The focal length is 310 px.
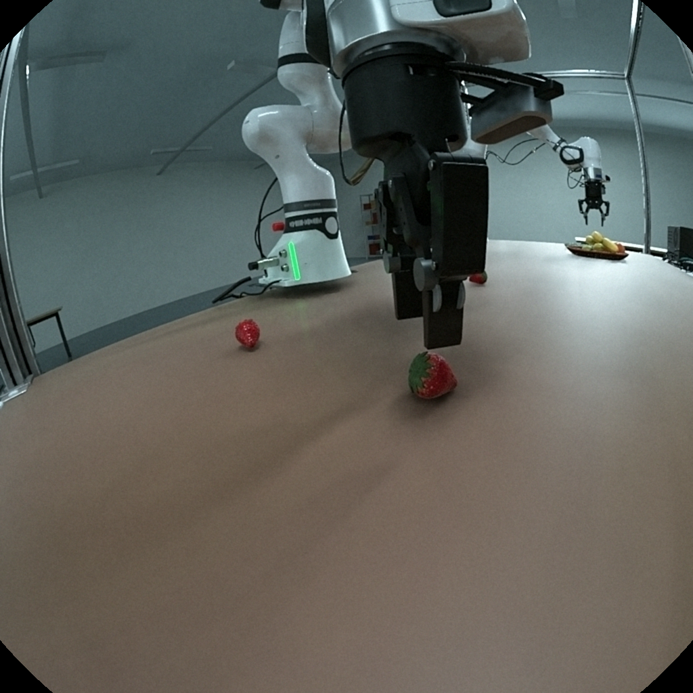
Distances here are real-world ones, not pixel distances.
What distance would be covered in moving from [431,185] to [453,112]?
61 millimetres

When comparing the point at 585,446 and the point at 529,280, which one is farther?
the point at 529,280

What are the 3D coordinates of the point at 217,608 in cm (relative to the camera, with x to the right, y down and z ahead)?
(-5.2, 10.6, 8.8)

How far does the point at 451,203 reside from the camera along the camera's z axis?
120 mm

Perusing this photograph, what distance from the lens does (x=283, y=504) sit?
0.145 m

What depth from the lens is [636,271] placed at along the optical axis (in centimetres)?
67.6

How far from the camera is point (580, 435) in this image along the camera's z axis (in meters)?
0.154

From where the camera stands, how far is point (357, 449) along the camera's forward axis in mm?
182

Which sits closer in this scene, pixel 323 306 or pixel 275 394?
pixel 275 394

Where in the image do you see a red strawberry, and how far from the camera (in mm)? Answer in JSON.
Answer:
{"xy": [427, 374], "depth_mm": 209}

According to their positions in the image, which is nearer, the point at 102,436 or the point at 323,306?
the point at 102,436

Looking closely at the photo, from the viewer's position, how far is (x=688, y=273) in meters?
0.700

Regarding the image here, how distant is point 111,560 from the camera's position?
101 millimetres

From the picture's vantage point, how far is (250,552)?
11.7 centimetres

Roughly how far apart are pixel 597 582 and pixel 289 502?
15.1cm

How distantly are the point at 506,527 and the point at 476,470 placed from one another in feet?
0.134

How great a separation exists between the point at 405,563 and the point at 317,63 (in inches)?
28.41

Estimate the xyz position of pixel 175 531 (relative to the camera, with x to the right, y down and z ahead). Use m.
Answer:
(-0.088, 0.096, 0.125)
